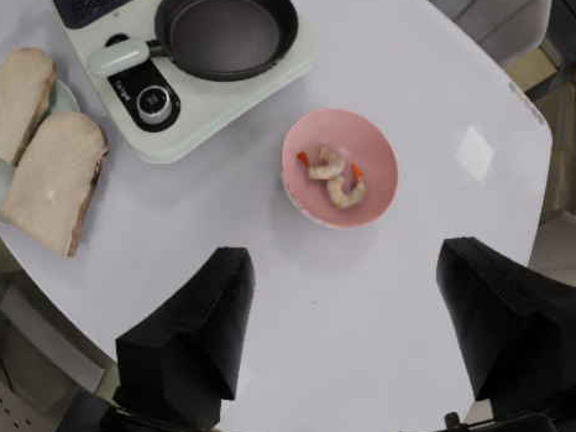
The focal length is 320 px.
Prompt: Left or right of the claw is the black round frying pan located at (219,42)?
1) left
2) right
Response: 1

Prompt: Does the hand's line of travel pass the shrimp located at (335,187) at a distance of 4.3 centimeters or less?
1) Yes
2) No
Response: 2

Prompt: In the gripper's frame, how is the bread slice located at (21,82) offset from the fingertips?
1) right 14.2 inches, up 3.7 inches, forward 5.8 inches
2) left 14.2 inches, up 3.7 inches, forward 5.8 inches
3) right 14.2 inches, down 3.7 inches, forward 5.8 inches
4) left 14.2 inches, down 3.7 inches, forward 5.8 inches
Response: 2

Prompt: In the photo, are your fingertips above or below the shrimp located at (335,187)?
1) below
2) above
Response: 1

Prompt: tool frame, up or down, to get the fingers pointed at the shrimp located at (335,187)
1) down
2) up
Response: 1

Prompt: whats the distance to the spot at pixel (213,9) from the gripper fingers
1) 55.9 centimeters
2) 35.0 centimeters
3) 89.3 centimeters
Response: 2

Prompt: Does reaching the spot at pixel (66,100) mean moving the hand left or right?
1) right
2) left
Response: 2

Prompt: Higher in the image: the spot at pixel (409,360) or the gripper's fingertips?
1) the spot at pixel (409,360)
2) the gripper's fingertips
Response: 2

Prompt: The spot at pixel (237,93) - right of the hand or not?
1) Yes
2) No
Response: 2

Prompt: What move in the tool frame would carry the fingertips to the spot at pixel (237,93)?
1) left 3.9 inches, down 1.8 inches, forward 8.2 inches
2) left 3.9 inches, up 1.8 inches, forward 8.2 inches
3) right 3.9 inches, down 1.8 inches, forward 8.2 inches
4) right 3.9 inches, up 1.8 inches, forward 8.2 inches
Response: 2

